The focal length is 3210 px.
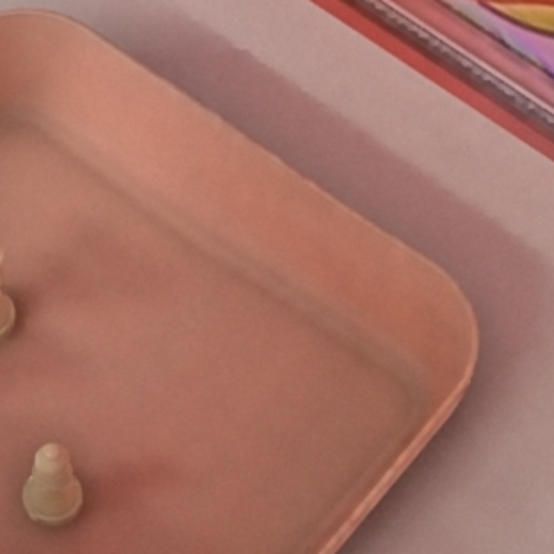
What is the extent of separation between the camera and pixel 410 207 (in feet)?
3.210

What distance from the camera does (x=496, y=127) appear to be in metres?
0.994

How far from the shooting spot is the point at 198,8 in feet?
3.310

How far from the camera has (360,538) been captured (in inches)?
36.42

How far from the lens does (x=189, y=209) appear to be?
0.965m

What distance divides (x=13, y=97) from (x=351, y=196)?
4.23 inches

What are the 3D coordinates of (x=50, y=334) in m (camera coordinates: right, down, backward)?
(-0.067, 0.017, -0.949)

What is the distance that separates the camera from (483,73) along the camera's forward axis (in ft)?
3.372

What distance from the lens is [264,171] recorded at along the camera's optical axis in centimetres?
94.2

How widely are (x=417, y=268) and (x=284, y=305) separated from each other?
0.051 m

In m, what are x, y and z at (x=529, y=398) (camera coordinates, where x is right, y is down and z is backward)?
(0.075, 0.036, -0.950)

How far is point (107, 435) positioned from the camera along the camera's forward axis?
3.064 feet

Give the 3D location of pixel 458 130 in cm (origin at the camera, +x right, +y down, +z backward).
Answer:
(5.6, -4.5, -99.2)

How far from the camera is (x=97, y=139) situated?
97.4cm

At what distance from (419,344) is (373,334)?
1.6cm
